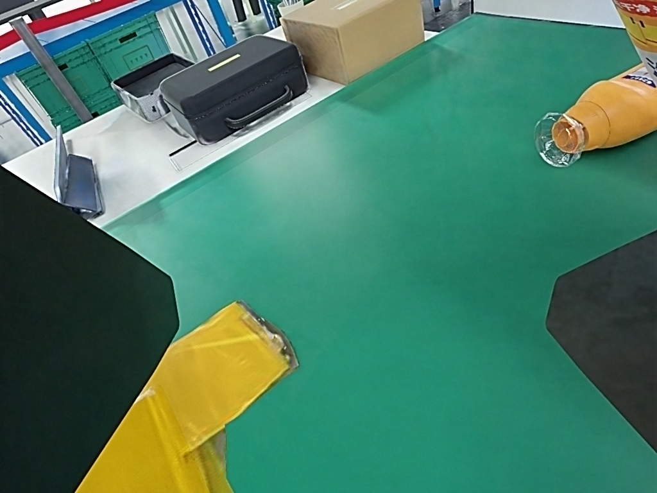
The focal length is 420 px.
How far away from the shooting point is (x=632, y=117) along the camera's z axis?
0.458 m

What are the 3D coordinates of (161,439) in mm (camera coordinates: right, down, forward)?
(-153, 177, 383)

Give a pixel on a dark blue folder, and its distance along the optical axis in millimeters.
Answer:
[82, 192], 754 millimeters

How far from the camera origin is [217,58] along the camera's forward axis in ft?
2.871

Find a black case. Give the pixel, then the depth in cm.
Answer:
(255, 77), 78.9 cm

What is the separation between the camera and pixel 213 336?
0.457m

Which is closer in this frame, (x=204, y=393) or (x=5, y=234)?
(x=5, y=234)

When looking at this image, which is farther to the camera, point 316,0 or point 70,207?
point 316,0

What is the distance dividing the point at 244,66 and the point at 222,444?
2.221 feet

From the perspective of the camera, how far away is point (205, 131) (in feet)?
2.589

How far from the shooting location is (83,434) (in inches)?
2.11

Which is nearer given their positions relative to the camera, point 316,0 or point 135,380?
point 135,380

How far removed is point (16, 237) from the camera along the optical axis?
0.042 metres

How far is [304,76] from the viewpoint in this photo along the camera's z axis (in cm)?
85.2

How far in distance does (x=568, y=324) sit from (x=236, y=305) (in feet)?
1.423

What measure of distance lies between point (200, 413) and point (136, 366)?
1.205 ft

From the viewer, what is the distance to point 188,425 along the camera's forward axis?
389 mm

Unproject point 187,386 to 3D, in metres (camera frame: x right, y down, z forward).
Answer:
(-0.142, 0.141, 0.420)

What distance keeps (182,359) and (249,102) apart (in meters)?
0.539
